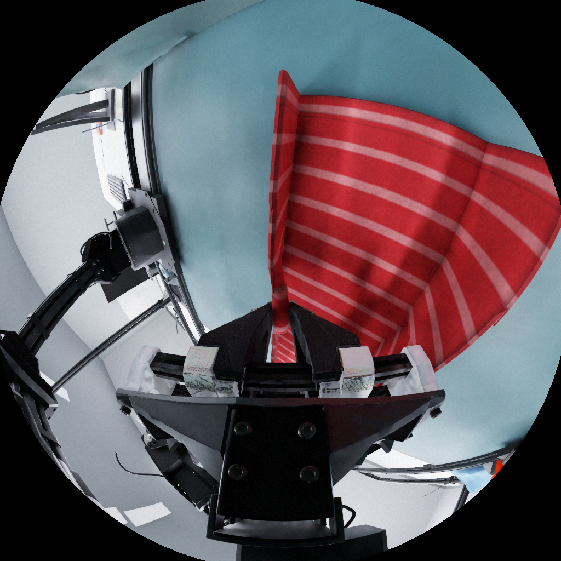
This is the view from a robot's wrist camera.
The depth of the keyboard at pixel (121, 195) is 573 mm.
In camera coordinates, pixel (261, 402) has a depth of 53 mm.
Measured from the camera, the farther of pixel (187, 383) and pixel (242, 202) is pixel (242, 202).
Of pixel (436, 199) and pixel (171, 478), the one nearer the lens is pixel (436, 199).
